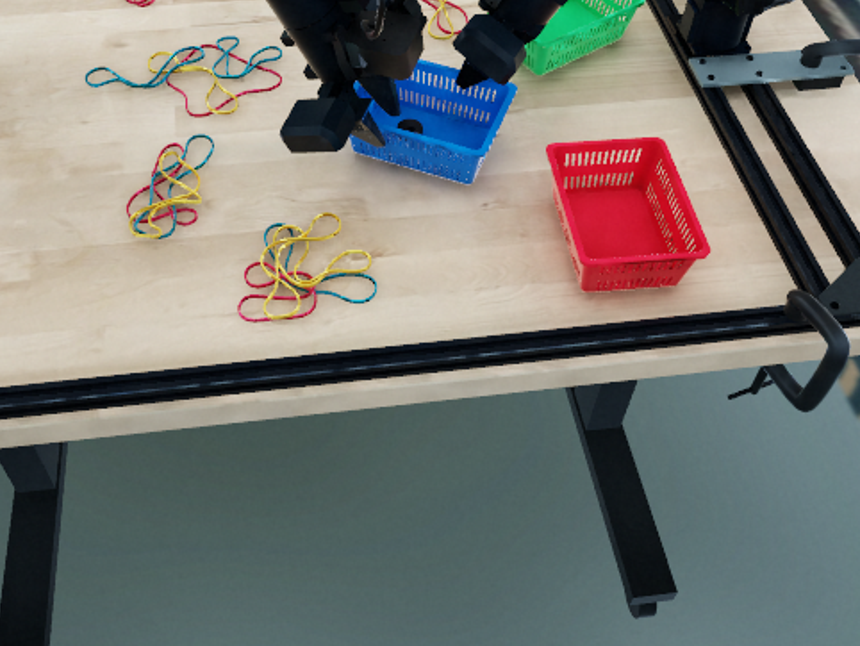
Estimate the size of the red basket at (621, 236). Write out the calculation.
Real size ≈ 14.8 cm
Opposite edges: (606, 139), (650, 287)
Size in the image = sqrt((650 - 606)^2 + (287 - 139)^2) = 154 px
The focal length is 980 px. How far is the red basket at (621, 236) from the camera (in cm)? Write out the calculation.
Depth = focal length * real size / size in the image = 980 * 14.8 / 154 = 94.2 cm
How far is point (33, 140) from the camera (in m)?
1.012
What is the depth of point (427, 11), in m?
1.166
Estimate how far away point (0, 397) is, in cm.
79.2
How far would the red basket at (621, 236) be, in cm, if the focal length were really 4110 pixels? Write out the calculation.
Depth = focal length * real size / size in the image = 4110 * 14.8 / 154 = 395.0 cm
